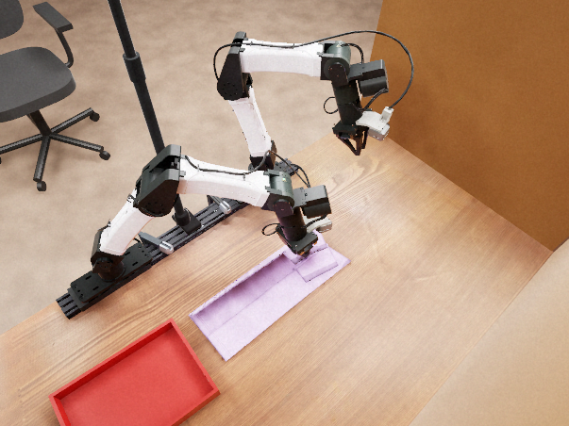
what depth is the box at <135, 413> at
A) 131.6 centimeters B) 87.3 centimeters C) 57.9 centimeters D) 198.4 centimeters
B)
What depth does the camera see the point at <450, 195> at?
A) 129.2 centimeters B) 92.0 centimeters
A)
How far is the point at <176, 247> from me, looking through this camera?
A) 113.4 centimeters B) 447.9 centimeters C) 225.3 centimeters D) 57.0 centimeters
A)
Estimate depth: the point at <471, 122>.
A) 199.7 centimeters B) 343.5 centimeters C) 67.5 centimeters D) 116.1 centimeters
D)
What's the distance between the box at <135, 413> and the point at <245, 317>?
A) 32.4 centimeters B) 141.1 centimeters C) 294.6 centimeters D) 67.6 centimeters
A)
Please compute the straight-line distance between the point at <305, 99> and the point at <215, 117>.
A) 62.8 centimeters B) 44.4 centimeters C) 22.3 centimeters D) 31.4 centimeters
A)
